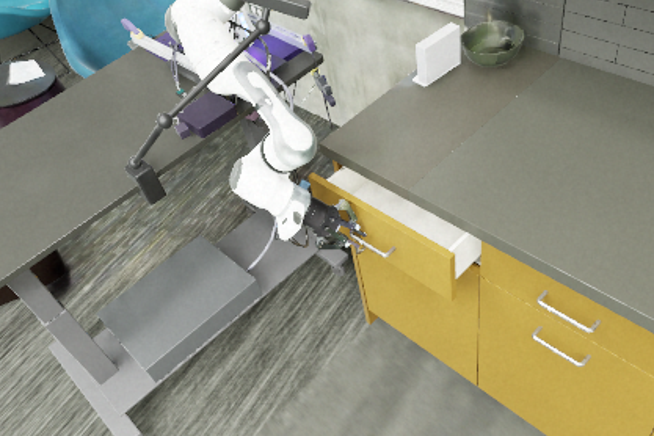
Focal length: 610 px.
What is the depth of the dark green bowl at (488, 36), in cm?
170.6
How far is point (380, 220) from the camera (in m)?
1.43
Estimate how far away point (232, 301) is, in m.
2.12
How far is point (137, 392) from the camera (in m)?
2.04
